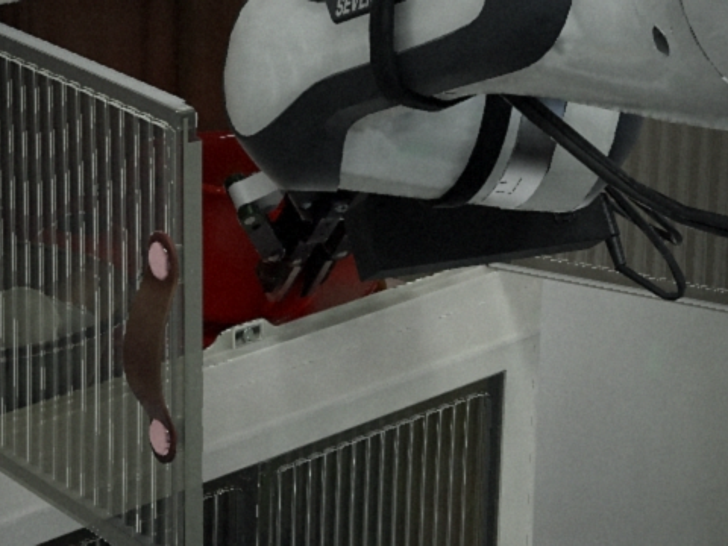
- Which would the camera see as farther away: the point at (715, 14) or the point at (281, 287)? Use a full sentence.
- Of the point at (715, 14) and the point at (281, 287), the one sitting further away is the point at (281, 287).
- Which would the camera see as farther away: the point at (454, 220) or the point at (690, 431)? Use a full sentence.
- Of the point at (454, 220) and the point at (690, 431), the one sitting further away is the point at (690, 431).
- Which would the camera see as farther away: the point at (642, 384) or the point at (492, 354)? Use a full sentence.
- Of the point at (642, 384) and the point at (492, 354), the one sitting further away is the point at (642, 384).
